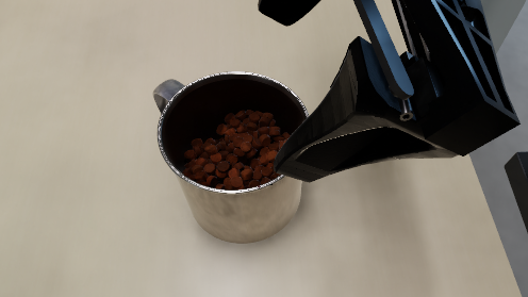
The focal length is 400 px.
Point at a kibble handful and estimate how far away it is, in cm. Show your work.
Position in the image: (244, 134)
Endpoints: (228, 145), (269, 112)
Size in the image = √((269 − 228)² + (145 − 112)²) = 53 px
Physical size ≈ 3.4 cm
Distance from the camera = focal length × physical size / size in the image = 400 × 3.4 / 53 = 25.7 cm
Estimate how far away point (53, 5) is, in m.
0.372
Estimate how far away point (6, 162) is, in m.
0.287
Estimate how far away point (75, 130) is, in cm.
30.5
